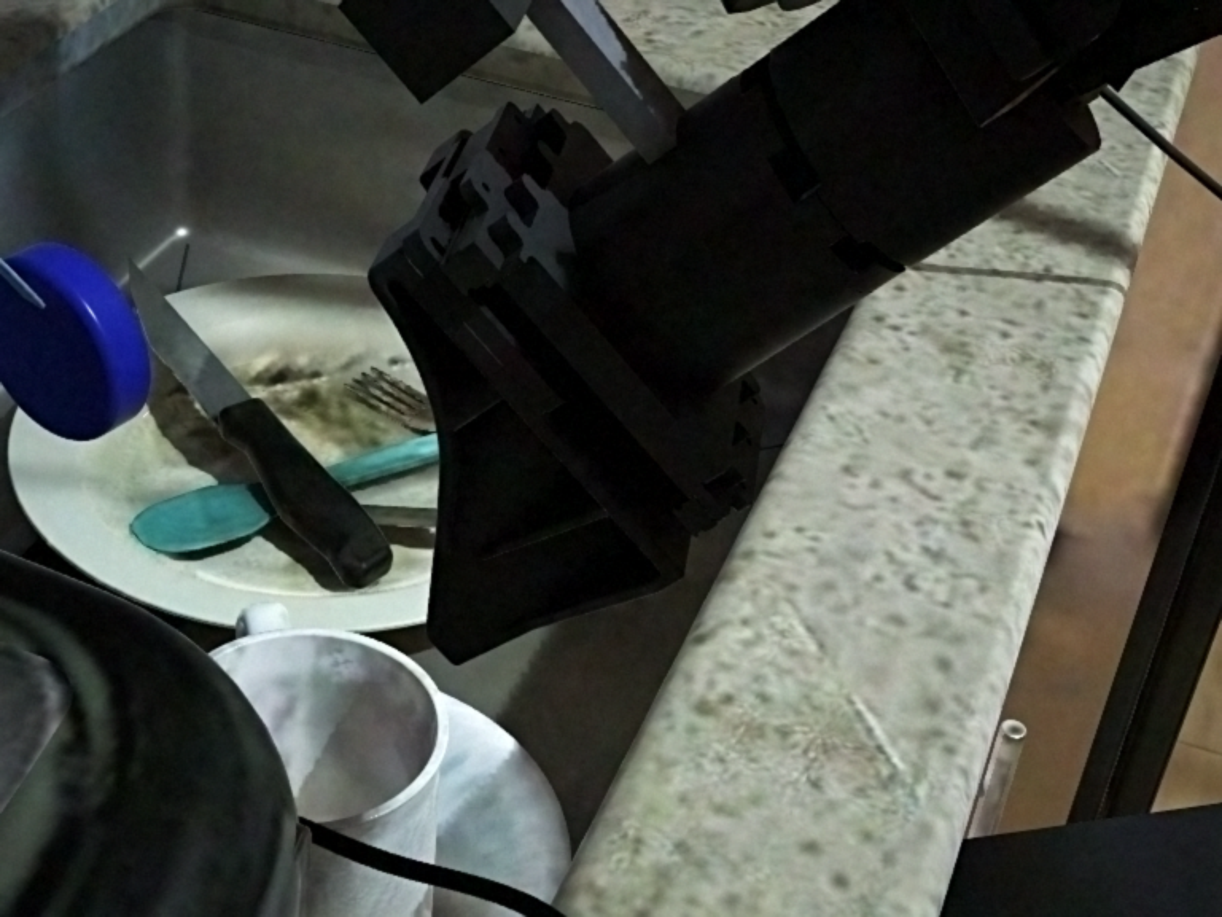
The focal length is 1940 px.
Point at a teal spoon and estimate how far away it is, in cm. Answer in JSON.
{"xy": [234, 510], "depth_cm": 84.8}
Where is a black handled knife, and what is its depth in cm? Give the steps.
Location: (352, 543)
Edges: (229, 443), (268, 406)
Span in the image = √((268 − 229)² + (443 − 406)²) = 54 px
Physical span ≈ 2.4 cm
Distance from the camera = focal length × physical span / span in the image = 1940 × 2.4 / 54 = 86.2 cm
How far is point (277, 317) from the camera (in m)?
0.959
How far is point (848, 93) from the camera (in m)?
0.396
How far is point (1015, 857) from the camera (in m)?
0.617
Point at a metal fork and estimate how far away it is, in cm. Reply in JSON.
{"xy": [422, 411], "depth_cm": 93.2}
